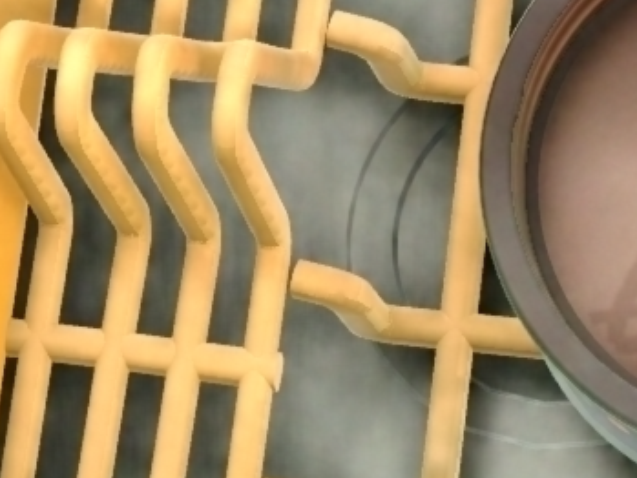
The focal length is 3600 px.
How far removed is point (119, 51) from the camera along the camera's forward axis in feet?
1.280

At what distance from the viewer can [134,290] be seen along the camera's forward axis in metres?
0.400

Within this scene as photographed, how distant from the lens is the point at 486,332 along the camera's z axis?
40.8 cm

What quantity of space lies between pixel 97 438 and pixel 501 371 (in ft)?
0.165

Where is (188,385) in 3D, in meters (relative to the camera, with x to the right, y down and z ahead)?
(-0.014, 0.016, 0.396)

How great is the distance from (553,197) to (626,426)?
0.093 feet

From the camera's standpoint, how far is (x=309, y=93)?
426mm

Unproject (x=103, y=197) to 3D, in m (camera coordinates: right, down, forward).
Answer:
(-0.023, -0.004, 0.393)

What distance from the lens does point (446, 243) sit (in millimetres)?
421

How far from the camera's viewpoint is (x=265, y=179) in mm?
389

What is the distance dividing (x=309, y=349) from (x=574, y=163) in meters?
0.048

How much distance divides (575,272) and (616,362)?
1.1 cm

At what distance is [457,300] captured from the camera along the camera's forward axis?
0.409 m

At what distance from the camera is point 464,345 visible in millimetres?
408

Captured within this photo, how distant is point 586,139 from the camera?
386 millimetres

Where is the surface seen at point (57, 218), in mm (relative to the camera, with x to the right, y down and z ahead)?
(-29, -2, 402)
